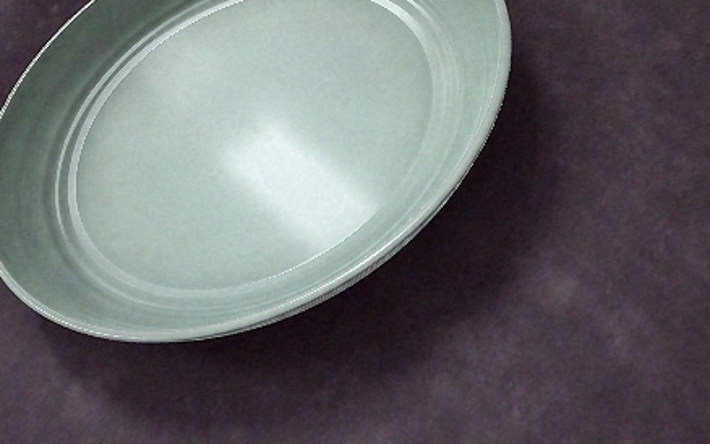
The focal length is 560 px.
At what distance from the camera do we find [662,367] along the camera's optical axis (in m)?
0.146

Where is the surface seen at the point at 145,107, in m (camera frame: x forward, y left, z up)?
(0.233, 0.091, 0.049)

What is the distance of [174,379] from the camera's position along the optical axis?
0.171 metres

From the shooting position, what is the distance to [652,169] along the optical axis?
0.173m

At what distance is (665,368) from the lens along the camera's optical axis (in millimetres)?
145

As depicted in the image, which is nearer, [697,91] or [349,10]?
[697,91]

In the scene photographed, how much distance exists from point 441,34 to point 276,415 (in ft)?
0.472

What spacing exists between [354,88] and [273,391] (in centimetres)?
11.2

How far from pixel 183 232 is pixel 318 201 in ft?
0.162

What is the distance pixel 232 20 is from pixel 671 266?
19.5 centimetres

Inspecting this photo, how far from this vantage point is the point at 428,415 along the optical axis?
151mm

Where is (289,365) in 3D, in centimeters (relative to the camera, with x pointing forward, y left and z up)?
(16.5, 2.0, -4.2)

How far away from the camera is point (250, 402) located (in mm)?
162

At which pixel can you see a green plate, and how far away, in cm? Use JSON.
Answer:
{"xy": [286, 114], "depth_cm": 21.1}

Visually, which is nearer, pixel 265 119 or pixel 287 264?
pixel 287 264

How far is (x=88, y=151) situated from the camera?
227 millimetres

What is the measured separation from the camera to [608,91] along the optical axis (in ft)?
0.623

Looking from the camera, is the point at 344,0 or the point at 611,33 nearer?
the point at 611,33
